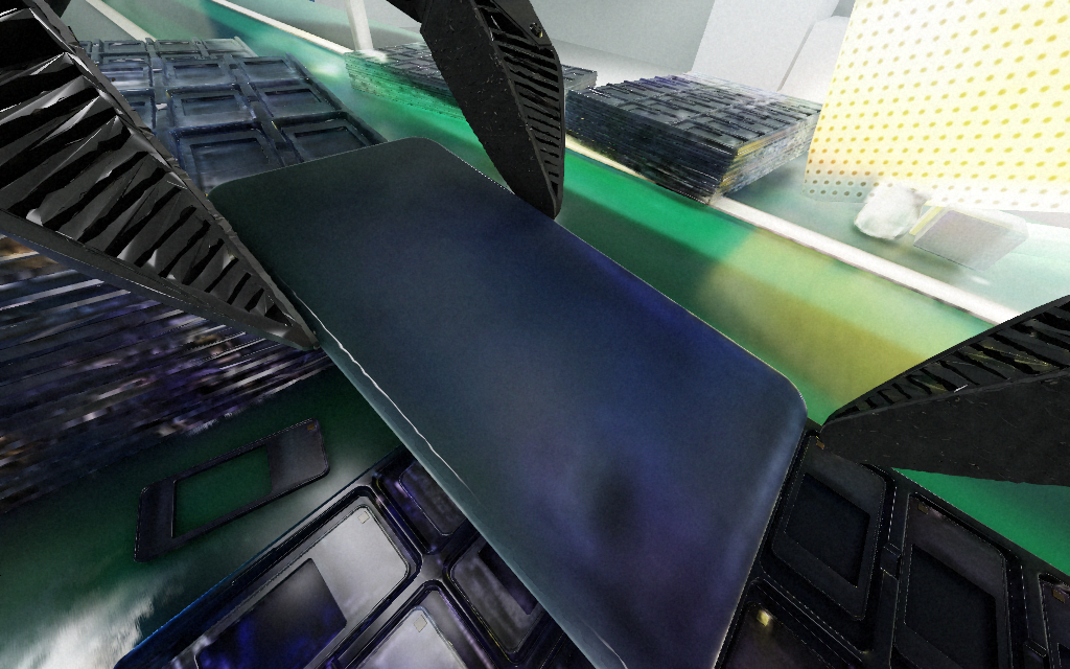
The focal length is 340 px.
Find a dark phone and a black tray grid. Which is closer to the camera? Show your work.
Dark phone: pixel (608, 466), depth ≈ 6.6 cm
Black tray grid: pixel (467, 626), depth ≈ 17.5 cm
Depths: 6.6 < 17.5
Closer: dark phone
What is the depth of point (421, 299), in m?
0.083
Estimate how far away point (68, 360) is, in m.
0.194
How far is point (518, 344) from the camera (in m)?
0.080
